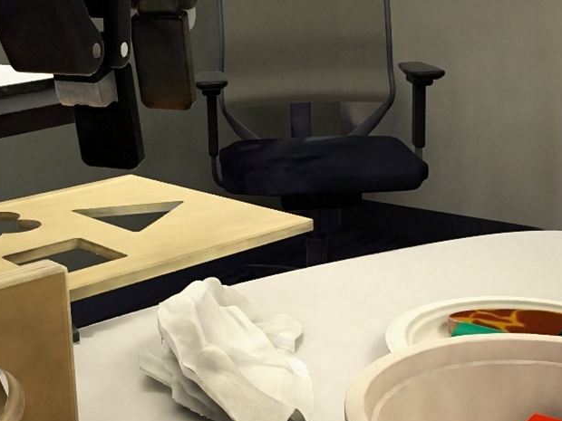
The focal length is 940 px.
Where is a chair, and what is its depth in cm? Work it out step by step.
Location: (267, 167)
Endpoints: (207, 117), (444, 73)
Apparent size = √((444 − 207)² + (117 − 73)²) = 241 px
True size ≈ 58.5 cm
Distance = focal length × true size ÷ apparent size = 940 × 58.5 ÷ 241 = 228.2 cm
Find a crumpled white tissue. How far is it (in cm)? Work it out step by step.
Location: (224, 334)
Endpoints: (157, 307), (313, 412)
Apparent size = √((313 − 157)² + (412 − 307)²) = 188 px
True size ≈ 9.9 cm
Distance = focal length × true size ÷ apparent size = 940 × 9.9 ÷ 188 = 49.5 cm
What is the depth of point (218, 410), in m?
0.47
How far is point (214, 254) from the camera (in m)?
0.35
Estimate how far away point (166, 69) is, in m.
0.36
